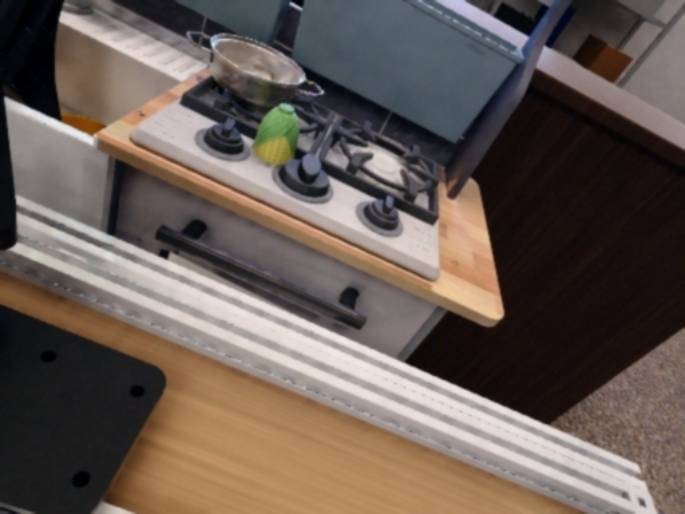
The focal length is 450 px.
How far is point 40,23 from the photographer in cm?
37.0

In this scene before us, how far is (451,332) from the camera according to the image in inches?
38.79

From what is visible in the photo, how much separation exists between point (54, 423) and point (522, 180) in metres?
0.74

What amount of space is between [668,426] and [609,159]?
3.506 feet

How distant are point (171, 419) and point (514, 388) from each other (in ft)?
3.27

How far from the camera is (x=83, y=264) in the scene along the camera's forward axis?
0.812 ft

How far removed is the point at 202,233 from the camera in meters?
0.42

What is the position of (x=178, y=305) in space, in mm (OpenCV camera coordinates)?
(-93, 28, 254)

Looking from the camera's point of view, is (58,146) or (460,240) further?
(460,240)

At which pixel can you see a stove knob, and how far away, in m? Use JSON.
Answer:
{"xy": [380, 217], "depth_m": 0.403}

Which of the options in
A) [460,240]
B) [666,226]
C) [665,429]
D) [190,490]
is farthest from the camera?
[665,429]

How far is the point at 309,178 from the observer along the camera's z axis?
386mm

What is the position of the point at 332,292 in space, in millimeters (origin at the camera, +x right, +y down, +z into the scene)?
(-10, 34, 433)

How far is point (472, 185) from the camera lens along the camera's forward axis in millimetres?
619

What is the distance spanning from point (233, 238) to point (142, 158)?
107 mm

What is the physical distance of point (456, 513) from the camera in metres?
0.25

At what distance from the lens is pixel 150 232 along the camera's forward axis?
1.462ft

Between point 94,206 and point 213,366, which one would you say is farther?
point 94,206
